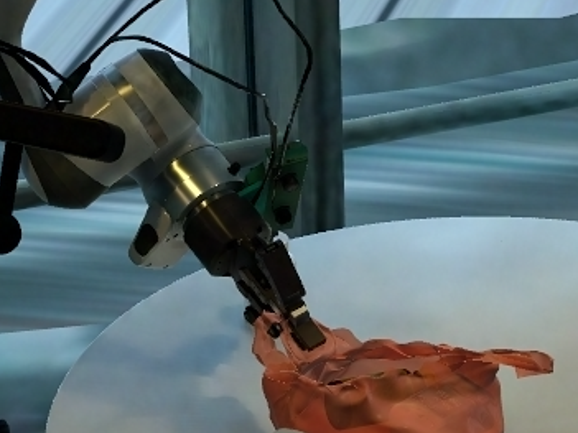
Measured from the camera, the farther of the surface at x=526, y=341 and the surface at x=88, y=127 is the surface at x=526, y=341.
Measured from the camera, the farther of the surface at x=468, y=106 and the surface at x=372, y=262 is the surface at x=468, y=106.
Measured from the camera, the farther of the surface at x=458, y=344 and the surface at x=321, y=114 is the surface at x=321, y=114.
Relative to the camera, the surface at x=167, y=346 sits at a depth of 3.00 m.
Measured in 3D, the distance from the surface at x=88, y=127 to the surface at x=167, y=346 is 0.84 m.
